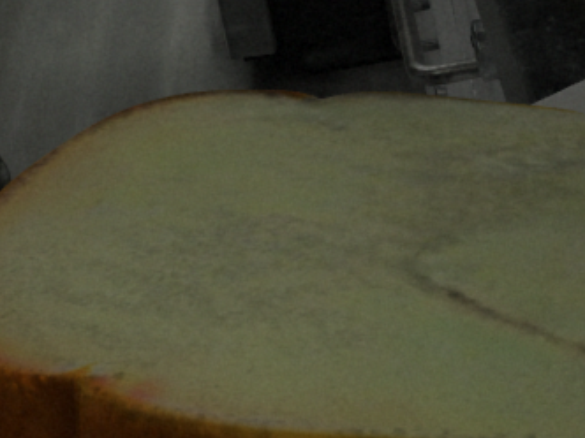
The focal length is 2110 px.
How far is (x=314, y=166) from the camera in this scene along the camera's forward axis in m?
0.32

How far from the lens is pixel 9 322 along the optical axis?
277 millimetres

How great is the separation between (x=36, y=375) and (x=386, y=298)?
4.7cm

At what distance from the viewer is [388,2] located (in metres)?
1.41

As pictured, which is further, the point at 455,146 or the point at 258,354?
the point at 455,146

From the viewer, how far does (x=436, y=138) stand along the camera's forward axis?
0.32 m

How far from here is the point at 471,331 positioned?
10.57 inches

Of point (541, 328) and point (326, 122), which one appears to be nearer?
point (541, 328)

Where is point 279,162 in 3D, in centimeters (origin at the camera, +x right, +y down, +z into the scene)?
(-0.2, -0.8, 31.7)

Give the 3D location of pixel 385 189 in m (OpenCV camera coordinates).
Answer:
(0.013, -0.004, 0.308)

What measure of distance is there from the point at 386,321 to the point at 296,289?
0.049 feet

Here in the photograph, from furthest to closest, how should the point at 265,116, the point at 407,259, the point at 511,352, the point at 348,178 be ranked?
the point at 265,116 → the point at 348,178 → the point at 407,259 → the point at 511,352

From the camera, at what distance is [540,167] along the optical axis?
31.2cm

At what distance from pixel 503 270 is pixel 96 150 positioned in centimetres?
7.4

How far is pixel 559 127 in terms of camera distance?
0.33 m

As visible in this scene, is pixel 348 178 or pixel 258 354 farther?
pixel 348 178

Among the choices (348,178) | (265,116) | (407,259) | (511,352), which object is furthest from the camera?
(265,116)

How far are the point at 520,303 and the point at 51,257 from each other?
6.6 cm

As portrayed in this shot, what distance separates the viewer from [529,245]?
289 mm

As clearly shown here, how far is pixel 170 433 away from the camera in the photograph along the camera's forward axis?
0.26 meters

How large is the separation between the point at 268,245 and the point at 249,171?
0.03 m

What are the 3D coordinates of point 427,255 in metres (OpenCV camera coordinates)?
(0.018, 0.005, 0.288)
